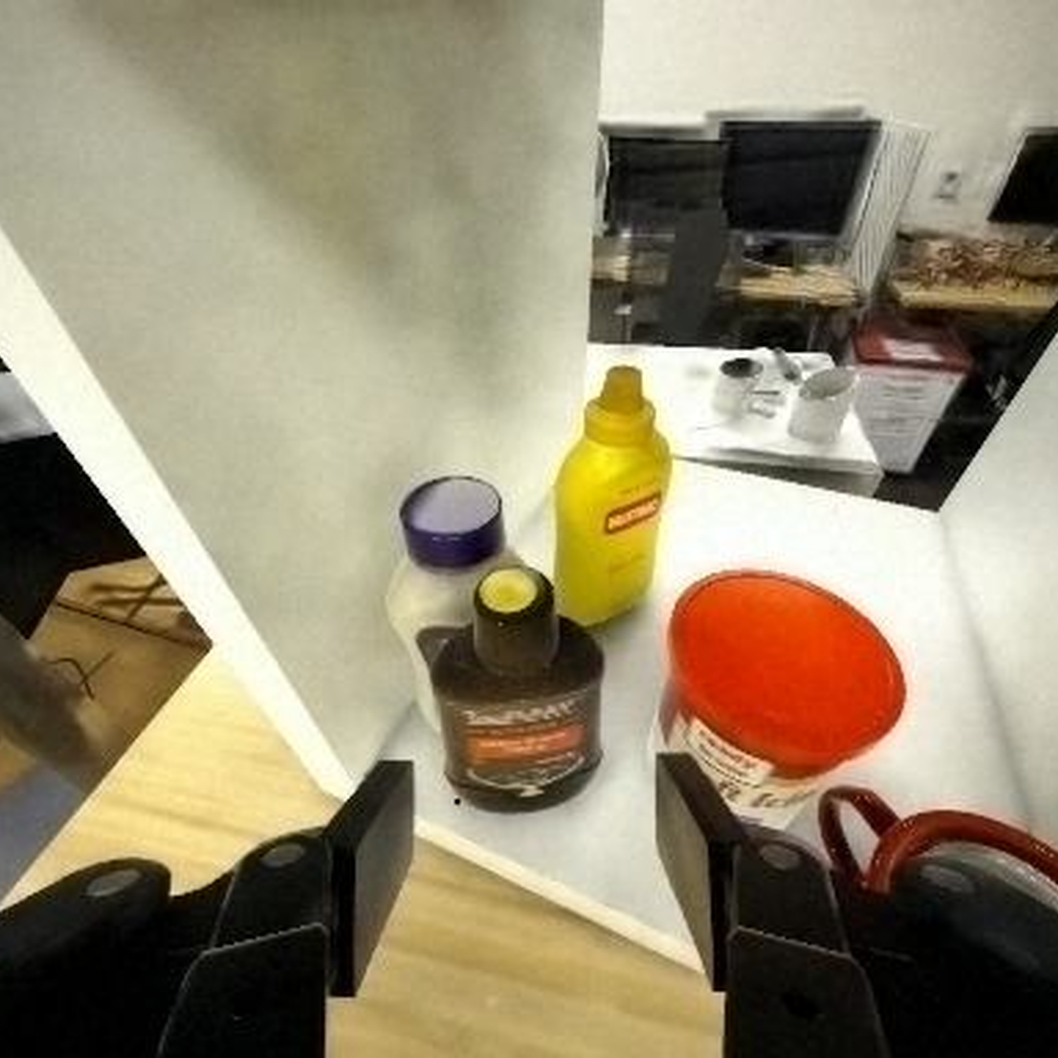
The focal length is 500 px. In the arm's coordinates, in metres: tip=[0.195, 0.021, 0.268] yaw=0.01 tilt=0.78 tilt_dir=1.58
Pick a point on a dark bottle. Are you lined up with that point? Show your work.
Dark bottle: pixel (489, 731)
Going straight down, the gripper lands at: (541, 958)
Gap right in the picture ≈ -0.020 m
Gap up in the picture ≈ 0.054 m
Picture right, in the arm's axes = (cos(yaw), sin(yaw)) = (cos(0.01), sin(0.01)) = (1.000, 0.010)
Picture up, in the arm's axes = (-sin(yaw), cos(yaw)) = (-0.010, 1.000)
Move = gap right × picture right + gap up × picture up = -0.020 × (1.000, 0.010) + 0.054 × (-0.010, 1.000) = (-0.021, 0.054) m
Goal = tip + move = (0.195, 0.021) + (-0.021, 0.054) = (0.174, 0.075) m
Distance to move = √((-0.021)² + 0.054²) = 0.058 m
Lined up (within 0.02 m)? 0.058 ≥ 0.02, so no
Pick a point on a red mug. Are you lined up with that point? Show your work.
Red mug: pixel (940, 827)
Going straight down, the gripper lands at: (541, 958)
Gap right in the picture ≈ 0.152 m
Gap up in the picture ≈ 0.021 m
Picture right, in the arm's axes = (cos(yaw), sin(yaw)) = (cos(0.01), sin(0.01)) = (1.000, 0.010)
Picture up, in the arm's axes = (-sin(yaw), cos(yaw)) = (-0.010, 1.000)
Move = gap right × picture right + gap up × picture up = 0.152 × (1.000, 0.010) + 0.021 × (-0.010, 1.000) = (0.152, 0.023) m
Goal = tip + move = (0.195, 0.021) + (0.152, 0.023) = (0.347, 0.044) m
Distance to move = √(0.152² + 0.023²) = 0.154 m
Lined up (within 0.02 m)? 0.154 ≥ 0.02, so no
